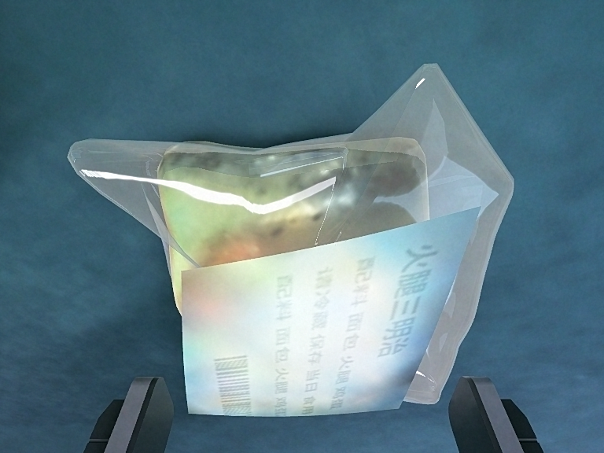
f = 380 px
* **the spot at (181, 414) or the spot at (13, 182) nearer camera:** the spot at (13, 182)
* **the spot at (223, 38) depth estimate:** 10.7 centimetres
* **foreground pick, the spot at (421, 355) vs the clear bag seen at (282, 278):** the clear bag seen at (282, 278)
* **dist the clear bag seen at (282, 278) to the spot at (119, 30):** 8.2 centimetres
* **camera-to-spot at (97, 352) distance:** 19.6 centimetres
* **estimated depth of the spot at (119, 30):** 10.6 centimetres
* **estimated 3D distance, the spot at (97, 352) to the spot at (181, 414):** 7.0 centimetres
